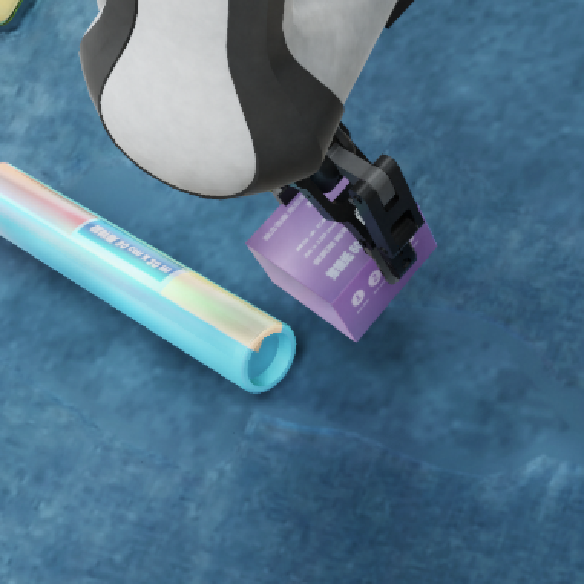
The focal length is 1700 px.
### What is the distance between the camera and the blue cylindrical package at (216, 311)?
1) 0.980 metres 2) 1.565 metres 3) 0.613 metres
1)

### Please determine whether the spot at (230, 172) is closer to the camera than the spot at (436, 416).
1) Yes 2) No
1)

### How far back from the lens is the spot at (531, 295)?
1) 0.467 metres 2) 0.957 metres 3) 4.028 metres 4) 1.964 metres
2)

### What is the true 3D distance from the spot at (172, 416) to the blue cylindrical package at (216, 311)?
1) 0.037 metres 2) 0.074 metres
2)

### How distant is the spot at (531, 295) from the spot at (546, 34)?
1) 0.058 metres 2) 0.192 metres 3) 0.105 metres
2)

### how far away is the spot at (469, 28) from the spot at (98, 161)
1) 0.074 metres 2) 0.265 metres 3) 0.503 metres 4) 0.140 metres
2)

